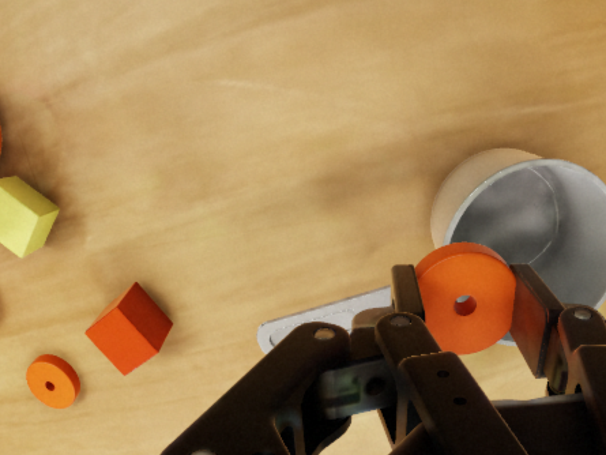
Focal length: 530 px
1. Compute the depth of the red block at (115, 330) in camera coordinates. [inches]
Roughly 10.2 inches.
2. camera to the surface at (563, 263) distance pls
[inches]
9.8 inches or so.
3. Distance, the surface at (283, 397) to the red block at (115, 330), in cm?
Estimated: 18.7 centimeters.
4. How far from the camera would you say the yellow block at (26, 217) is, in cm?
I'd say 24.6 centimeters.
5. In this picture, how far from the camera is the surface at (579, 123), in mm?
Looks like 243 millimeters.
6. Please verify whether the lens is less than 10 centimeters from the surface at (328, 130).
nope
